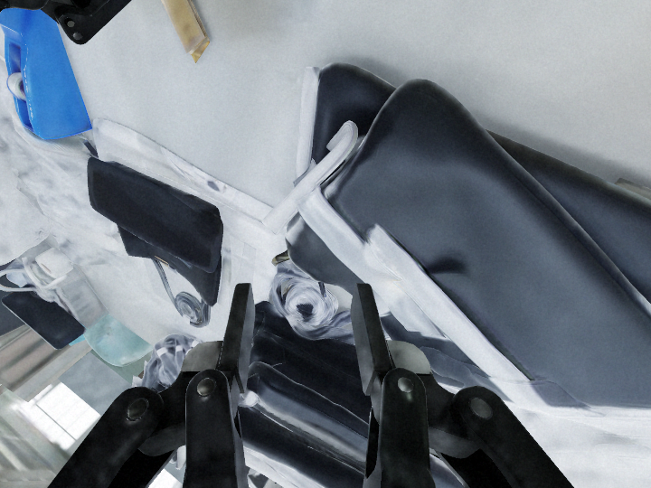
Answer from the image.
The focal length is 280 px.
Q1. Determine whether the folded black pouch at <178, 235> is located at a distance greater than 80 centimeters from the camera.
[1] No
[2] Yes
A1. 1

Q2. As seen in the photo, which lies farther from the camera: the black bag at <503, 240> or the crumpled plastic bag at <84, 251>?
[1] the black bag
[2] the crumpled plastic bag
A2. 2

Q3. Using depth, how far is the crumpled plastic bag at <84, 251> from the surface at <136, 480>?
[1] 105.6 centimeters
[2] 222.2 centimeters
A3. 1

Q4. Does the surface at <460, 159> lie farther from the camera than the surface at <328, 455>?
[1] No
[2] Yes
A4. 1

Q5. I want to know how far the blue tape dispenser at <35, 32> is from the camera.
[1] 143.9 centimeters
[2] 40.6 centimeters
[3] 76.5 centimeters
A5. 2

